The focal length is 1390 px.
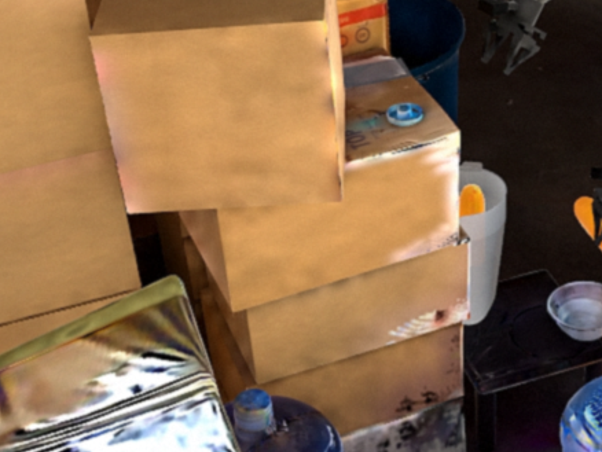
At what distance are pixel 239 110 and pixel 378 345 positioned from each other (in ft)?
2.006

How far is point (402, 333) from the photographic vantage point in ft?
7.988

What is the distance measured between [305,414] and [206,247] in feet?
1.053

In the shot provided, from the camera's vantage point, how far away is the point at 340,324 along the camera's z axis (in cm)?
237.6

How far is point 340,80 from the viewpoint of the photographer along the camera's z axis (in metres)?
2.190

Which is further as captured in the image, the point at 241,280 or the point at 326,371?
the point at 326,371

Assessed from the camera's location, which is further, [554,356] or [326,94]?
[554,356]

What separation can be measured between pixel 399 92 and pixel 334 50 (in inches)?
10.49

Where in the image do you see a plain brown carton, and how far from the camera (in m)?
(213, 77), 1.973 m

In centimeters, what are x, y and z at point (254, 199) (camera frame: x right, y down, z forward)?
(-6.9, -3.9, 209.4)

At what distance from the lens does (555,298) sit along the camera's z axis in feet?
8.887

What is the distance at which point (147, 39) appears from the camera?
194.2 centimetres

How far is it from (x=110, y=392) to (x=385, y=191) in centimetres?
59.7

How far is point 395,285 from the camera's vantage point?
236.9 cm

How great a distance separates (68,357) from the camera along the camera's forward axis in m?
1.947

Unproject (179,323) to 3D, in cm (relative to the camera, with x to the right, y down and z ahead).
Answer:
(-17.3, 13.9, 198.3)

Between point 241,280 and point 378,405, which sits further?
point 378,405

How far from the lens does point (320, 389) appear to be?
96.64 inches
